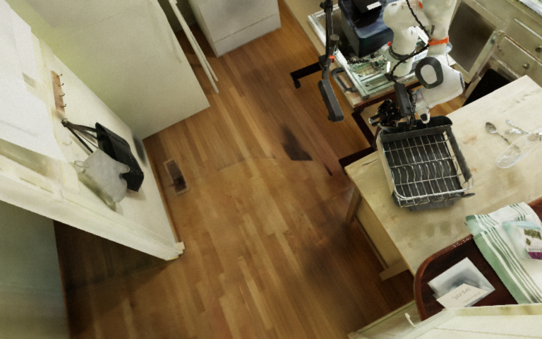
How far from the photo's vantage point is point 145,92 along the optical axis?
8.344ft

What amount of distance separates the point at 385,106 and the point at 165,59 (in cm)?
176.7

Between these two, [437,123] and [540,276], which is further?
[437,123]

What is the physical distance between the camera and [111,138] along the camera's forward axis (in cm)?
196.7

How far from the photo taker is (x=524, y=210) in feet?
3.88

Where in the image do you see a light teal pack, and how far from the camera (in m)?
(529, 243), 1.081 m

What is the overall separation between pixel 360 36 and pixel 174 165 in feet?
6.14

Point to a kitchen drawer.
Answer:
(527, 42)

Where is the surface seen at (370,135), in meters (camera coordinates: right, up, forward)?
(0.790, 0.273, 2.493)

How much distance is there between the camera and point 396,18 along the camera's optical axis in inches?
54.00

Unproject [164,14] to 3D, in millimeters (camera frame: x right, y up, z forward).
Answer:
(-704, 1019, 2060)

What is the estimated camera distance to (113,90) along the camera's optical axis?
2393 millimetres

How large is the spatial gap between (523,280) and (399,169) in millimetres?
582

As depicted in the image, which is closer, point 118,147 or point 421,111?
point 421,111

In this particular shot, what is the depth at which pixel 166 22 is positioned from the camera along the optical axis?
2109 mm

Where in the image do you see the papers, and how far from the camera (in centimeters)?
(455,287), 110.7 centimeters

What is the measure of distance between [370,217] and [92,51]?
2.10 metres

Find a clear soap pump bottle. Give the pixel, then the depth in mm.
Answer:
[511, 152], 1311 mm

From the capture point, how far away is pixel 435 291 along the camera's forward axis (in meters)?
1.11

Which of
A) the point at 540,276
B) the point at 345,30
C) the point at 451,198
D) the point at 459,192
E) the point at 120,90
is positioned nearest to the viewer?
the point at 540,276

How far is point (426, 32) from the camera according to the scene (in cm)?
108.6

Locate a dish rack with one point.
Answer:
(460, 162)
